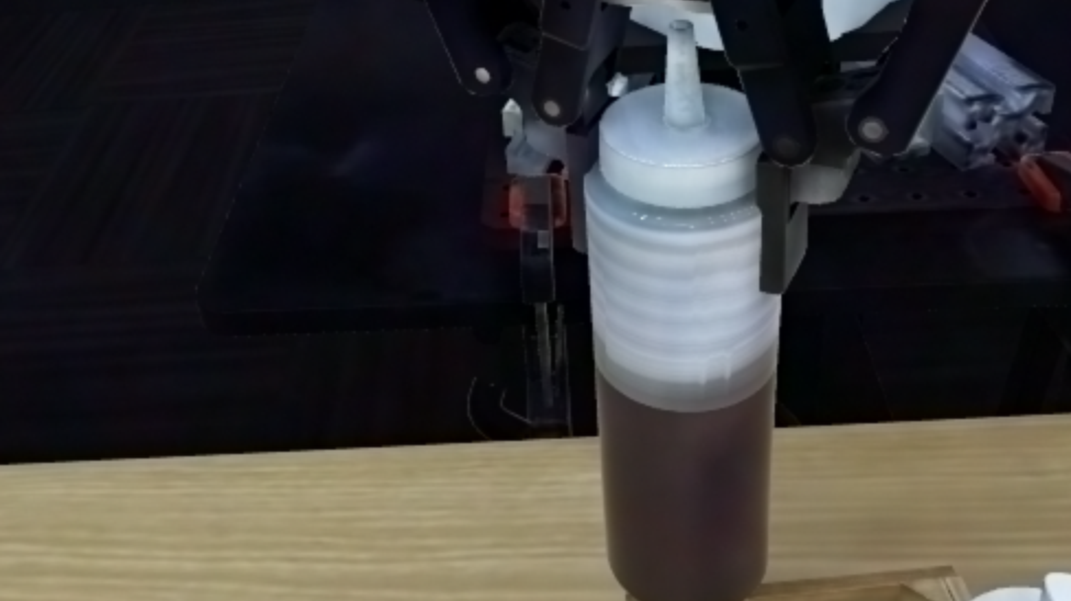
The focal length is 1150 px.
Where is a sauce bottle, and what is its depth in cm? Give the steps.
Location: (679, 505)
Edge pixels: (597, 391), (776, 380)
Size in the image = √((776 − 597)² + (391 − 380)²) = 179 px
Physical size ≈ 4.6 cm
Distance from the camera = focal length × physical size / size in the image = 1150 × 4.6 / 179 = 29.6 cm
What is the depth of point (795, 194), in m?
0.258
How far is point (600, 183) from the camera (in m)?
0.275
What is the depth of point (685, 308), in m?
0.270
